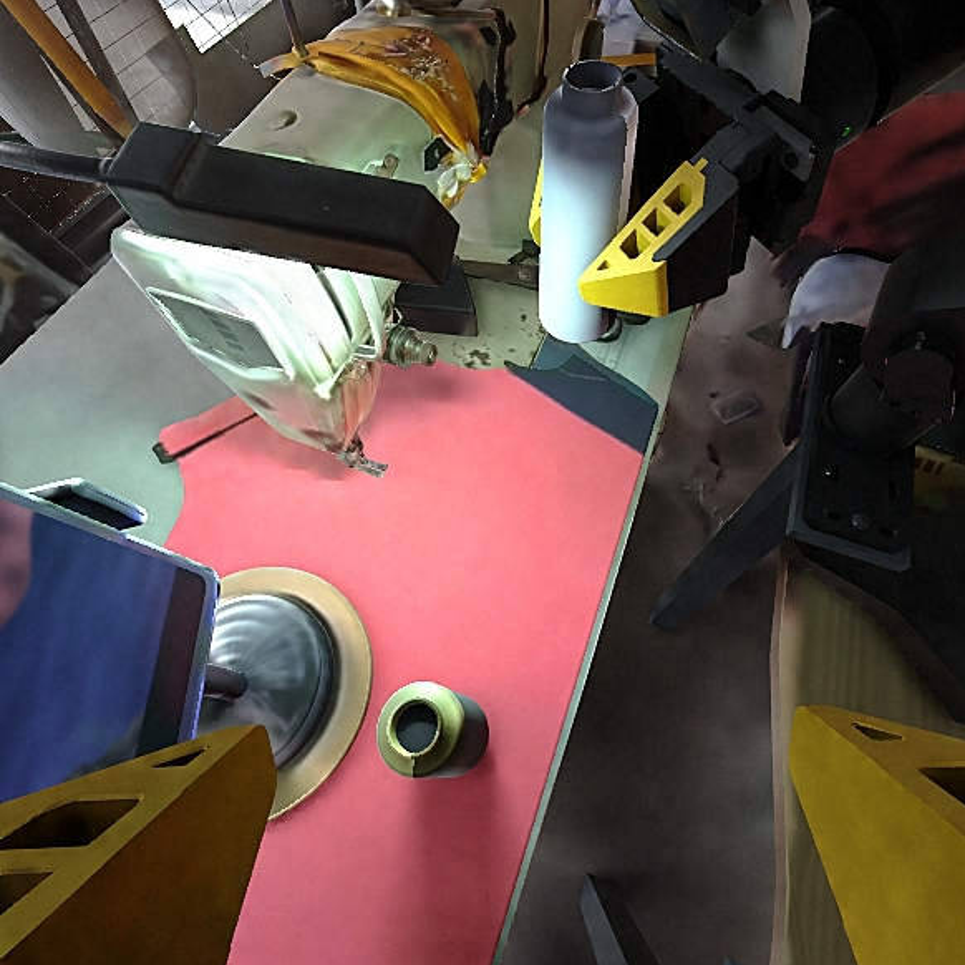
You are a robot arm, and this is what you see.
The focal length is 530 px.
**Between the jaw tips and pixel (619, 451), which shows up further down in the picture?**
the jaw tips

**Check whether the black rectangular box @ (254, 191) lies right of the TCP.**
no

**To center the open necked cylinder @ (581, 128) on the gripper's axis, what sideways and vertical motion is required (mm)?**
19 millimetres right, 122 millimetres up

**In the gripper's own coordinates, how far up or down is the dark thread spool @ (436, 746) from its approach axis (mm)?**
104 millimetres down

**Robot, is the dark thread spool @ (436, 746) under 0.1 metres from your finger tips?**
no

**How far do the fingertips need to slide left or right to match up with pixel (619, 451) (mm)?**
73 millimetres right

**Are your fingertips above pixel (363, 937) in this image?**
yes

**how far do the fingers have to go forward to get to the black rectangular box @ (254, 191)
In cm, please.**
8.4 centimetres

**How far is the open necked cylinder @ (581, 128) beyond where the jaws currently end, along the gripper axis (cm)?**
13.8 centimetres

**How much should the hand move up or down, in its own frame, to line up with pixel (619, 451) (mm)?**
51 millimetres down

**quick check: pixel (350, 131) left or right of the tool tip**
left

